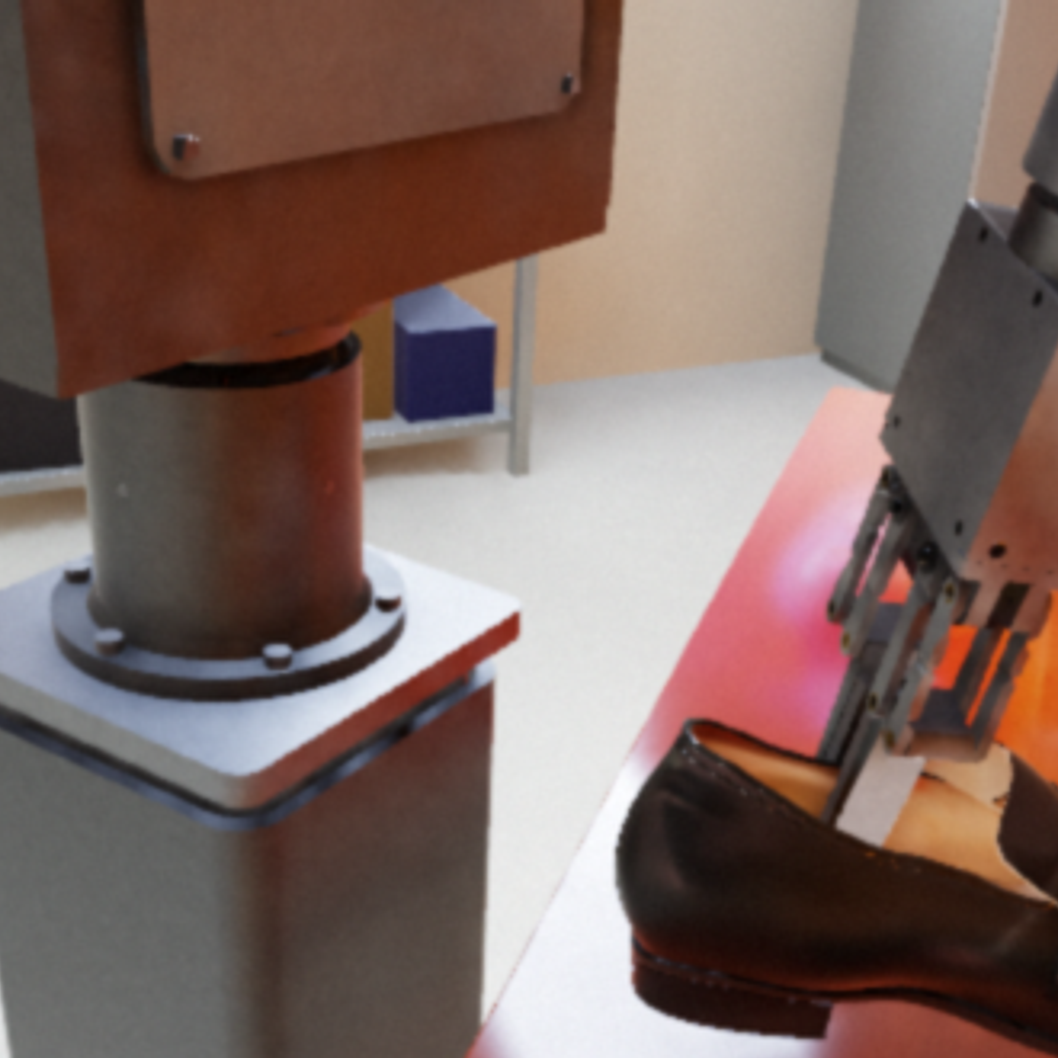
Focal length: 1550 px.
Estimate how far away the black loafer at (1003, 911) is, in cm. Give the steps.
Physical size ≈ 9.0 cm
Edge pixels: (991, 1032), (1019, 756)
Size in the image = √((1019 − 991)² + (1032 − 756)²) = 277 px
Depth = focal length × physical size / size in the image = 1550 × 9.0 / 277 = 50.4 cm
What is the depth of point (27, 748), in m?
0.584
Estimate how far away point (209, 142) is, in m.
0.426
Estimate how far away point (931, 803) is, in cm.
54.1
